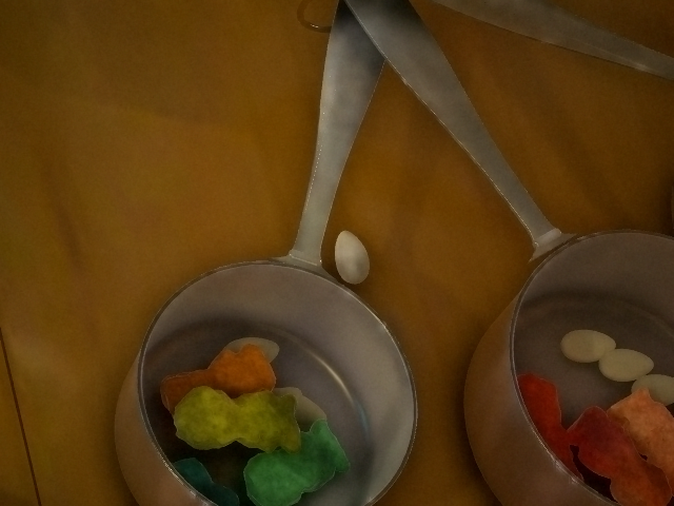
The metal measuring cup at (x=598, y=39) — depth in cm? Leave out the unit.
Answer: 52.2
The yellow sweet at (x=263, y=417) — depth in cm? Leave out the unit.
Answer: 48.6
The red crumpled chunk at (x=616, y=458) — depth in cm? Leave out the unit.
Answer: 51.2
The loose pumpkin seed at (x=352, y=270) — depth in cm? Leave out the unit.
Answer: 52.2
